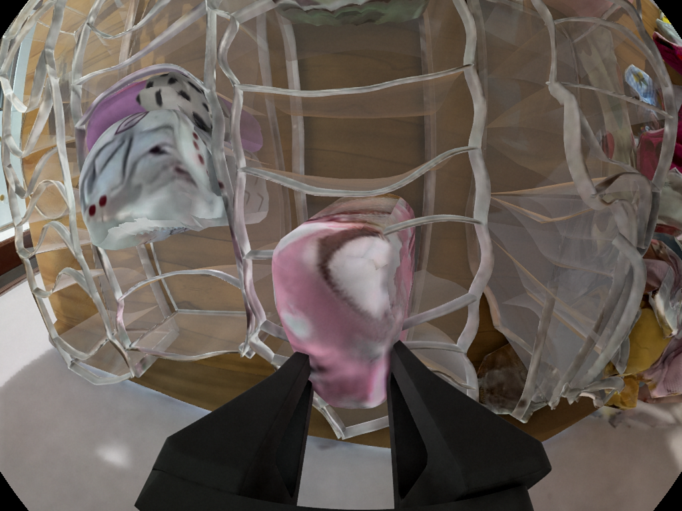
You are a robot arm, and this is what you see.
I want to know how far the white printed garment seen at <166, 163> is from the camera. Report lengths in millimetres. ~76 mm
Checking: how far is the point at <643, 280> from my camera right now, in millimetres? ~81 mm
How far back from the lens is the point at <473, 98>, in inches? ~3.2 in
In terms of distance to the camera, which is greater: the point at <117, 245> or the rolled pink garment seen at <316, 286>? the point at <117, 245>
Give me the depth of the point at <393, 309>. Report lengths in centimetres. ~9.1 cm
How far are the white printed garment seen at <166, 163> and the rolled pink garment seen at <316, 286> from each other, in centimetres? ~6.5 cm
